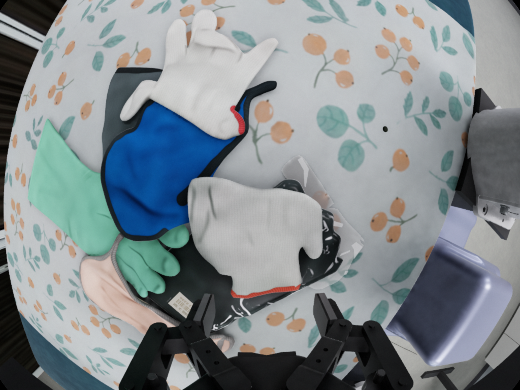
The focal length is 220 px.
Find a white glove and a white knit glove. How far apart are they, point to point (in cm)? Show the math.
White glove: at (200, 77), depth ≈ 18.9 cm
White knit glove: at (260, 225), depth ≈ 18.6 cm
Offset in the image plane ≈ 15.1 cm
Depth offset = 18.9 - 18.6 = 0.3 cm
Straight-line distance = sqrt(offset in the image plane^2 + depth offset^2) = sqrt(15.1^2 + 0.3^2) = 15.1 cm
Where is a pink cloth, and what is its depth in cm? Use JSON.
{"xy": [109, 281], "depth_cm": 21.4}
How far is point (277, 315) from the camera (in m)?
0.226
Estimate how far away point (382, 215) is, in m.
0.211
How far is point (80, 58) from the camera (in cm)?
18.8
